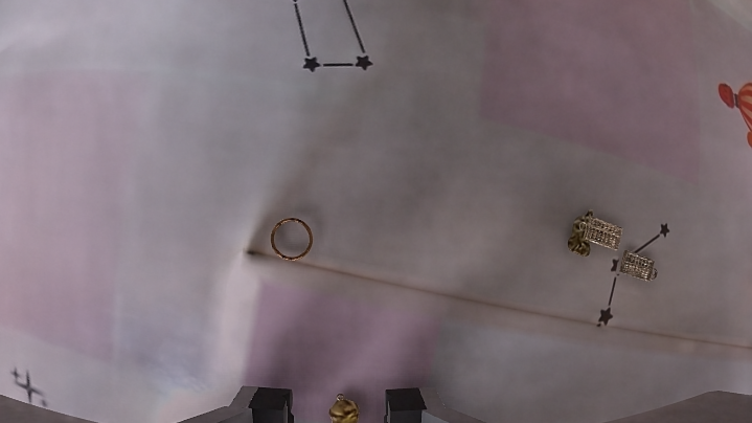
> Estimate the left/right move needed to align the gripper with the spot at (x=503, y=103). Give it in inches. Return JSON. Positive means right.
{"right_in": 2.1}
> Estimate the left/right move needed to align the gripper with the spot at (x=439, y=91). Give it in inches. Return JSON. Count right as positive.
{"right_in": 1.2}
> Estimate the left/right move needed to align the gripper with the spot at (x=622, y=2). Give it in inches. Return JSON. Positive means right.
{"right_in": 4.4}
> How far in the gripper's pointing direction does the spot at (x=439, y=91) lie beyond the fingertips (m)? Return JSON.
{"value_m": 0.007}
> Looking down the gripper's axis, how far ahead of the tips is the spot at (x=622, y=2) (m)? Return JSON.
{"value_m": 0.008}
